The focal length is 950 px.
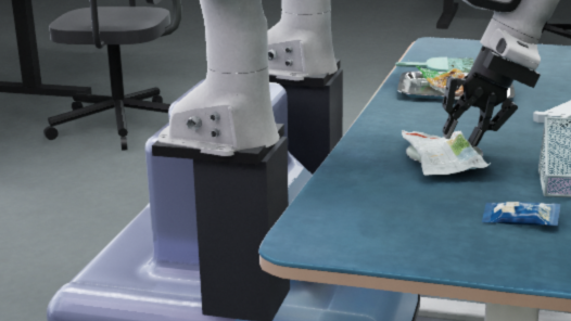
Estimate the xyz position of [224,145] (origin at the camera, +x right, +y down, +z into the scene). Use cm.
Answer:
(-11.0, -2.6, 171.5)

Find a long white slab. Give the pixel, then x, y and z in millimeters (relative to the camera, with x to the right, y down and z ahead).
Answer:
[568, 112], at (561, -96, 1886)

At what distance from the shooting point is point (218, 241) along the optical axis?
1788 millimetres

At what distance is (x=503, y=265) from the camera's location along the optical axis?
130.4 cm

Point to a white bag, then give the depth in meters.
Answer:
(464, 155), 1.650 meters

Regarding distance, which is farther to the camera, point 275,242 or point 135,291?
point 135,291

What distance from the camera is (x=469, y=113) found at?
1940 millimetres

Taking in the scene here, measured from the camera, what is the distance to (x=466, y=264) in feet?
4.29

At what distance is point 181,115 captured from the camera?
1.74 metres

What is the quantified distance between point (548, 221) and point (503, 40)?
33.5 centimetres

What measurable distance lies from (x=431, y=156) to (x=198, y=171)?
42.5 cm

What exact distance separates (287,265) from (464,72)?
1045 mm

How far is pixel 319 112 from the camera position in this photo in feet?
7.16

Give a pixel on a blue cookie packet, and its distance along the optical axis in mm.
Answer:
(514, 215), 1426 mm

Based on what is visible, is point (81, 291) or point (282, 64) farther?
point (282, 64)

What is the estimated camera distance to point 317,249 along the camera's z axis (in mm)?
1360

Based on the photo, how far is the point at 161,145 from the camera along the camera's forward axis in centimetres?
173.4

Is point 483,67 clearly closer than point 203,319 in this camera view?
Yes

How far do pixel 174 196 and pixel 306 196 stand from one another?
520 millimetres

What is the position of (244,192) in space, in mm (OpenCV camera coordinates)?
(-74, 59, 1737)

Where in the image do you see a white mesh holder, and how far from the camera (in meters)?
(545, 138), 1.570 meters
